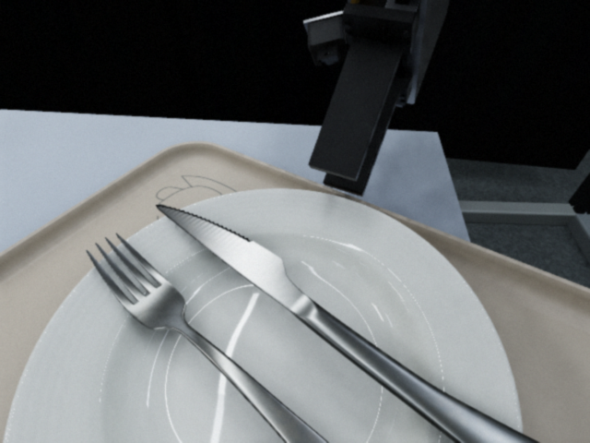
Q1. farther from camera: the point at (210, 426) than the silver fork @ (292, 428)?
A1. yes

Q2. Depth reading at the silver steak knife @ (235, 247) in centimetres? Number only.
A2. 18.9

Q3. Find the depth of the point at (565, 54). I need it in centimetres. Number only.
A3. 95.8

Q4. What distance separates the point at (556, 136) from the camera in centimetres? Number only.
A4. 110.9

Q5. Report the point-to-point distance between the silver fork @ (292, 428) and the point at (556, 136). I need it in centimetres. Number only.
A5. 133.9

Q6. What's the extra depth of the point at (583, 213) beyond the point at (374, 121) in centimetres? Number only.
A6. 91.9

